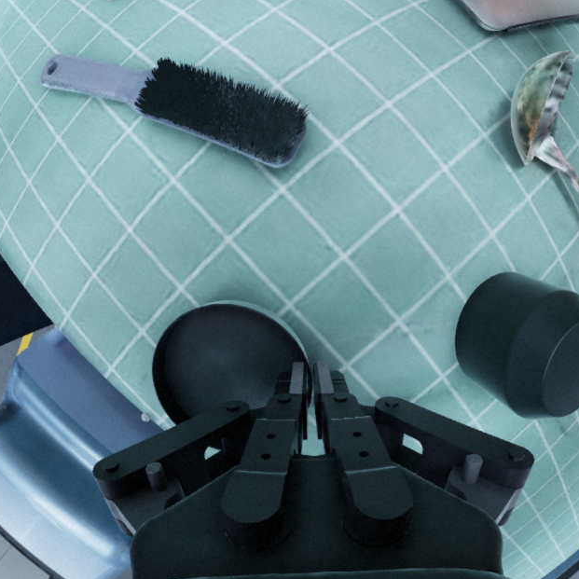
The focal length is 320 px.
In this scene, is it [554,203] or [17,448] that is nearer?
[554,203]

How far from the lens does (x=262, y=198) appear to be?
16.2cm

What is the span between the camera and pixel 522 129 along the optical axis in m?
0.113

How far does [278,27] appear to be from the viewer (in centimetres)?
14.5

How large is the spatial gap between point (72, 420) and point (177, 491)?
0.936 ft

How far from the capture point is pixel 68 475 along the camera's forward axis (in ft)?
0.734

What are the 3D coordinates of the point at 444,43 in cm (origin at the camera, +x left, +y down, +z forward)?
(-9.4, -15.7, 14.0)

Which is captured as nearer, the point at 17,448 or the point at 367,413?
the point at 367,413

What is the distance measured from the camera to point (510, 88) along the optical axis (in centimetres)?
14.1

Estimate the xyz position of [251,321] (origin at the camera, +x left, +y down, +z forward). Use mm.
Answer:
(19, 16, 156)

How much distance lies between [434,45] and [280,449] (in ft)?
0.736

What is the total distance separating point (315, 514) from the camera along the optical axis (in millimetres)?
57

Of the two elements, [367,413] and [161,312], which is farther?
[161,312]

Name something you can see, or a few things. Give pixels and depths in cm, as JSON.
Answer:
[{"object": "silver ladle", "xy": [541, 103], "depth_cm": 9.3}, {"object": "brush", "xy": [183, 110], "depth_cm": 13.7}, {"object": "black dice cup", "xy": [516, 365], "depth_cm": 11.2}]

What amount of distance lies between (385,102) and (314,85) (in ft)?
0.131

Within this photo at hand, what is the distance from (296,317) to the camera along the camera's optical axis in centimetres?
17.0

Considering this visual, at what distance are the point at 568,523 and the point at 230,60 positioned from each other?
0.554 m

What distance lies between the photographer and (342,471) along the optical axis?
0.214 ft
